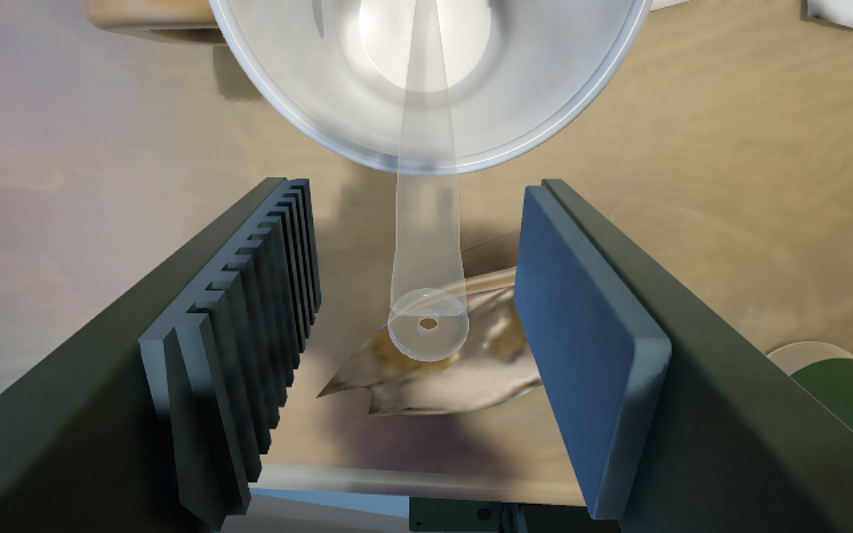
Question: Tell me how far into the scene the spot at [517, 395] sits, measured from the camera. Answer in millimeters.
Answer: 270 millimeters

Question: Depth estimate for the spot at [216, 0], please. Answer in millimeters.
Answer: 90 millimeters

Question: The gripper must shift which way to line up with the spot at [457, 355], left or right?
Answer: right

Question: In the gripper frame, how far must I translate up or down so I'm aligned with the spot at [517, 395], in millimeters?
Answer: 153 millimeters down

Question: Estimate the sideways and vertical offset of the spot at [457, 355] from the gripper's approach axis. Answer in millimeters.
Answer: 20 millimeters right, then 115 millimeters down

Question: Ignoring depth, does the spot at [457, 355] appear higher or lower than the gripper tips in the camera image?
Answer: lower

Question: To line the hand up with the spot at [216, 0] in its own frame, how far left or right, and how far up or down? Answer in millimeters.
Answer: 38 millimeters left, then 40 millimeters up

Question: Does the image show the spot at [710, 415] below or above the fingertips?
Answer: below

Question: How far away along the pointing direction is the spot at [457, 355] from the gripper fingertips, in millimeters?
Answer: 119 millimeters

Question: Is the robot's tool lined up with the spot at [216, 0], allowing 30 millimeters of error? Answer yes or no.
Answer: no

